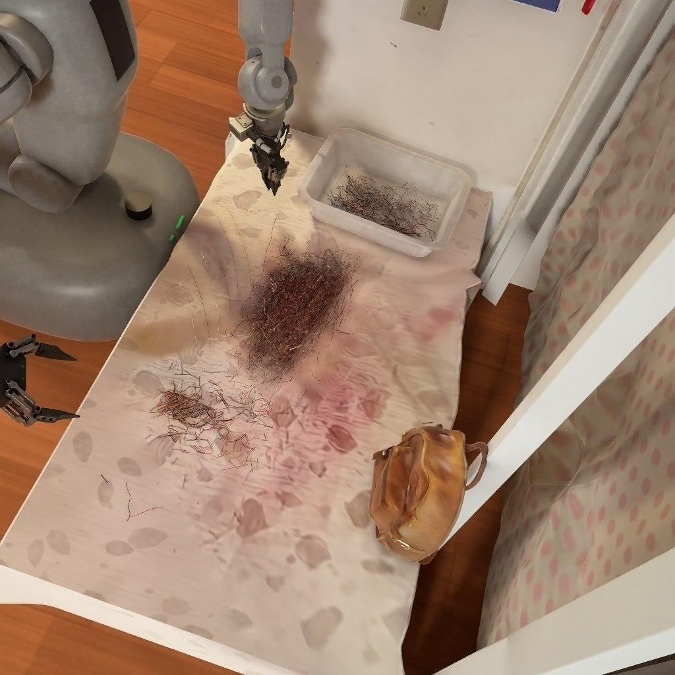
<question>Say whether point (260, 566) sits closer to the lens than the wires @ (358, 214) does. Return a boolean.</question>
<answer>True</answer>
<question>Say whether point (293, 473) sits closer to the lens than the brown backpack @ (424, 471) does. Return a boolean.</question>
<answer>False</answer>
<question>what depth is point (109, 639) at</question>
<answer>Point (109, 639) sits about 1.32 meters away.</answer>
